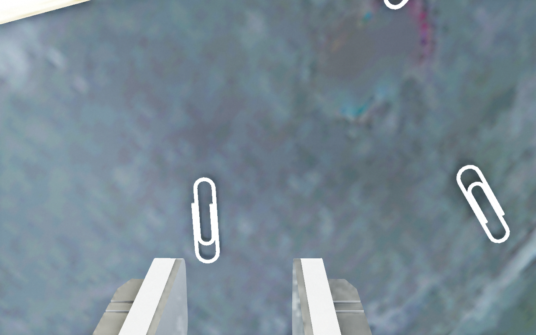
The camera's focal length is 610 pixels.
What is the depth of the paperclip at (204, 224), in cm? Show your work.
Physical span ≈ 2.8 cm
Opposite edges: (202, 177), (207, 263)
Apparent span = sqrt((207 - 202)^2 + (263 - 177)^2) = 86 px
Depth = focal length * physical span / apparent span = 610 * 2.8 / 86 = 19.9 cm
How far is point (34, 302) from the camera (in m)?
0.200
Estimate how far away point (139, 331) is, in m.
0.112
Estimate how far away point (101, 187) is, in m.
0.190
